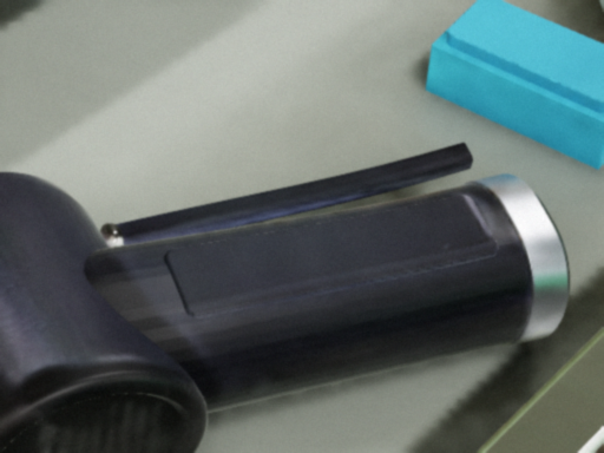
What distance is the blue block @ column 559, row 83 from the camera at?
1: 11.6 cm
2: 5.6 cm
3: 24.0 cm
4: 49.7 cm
4
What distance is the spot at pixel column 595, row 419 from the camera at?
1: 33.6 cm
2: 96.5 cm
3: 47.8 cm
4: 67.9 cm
1
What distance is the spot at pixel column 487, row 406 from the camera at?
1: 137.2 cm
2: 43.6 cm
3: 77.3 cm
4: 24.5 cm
2
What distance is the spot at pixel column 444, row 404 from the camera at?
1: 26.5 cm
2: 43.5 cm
2
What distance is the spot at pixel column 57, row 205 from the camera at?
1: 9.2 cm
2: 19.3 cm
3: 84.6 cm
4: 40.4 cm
4
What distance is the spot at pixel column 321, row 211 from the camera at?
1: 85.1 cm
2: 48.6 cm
2
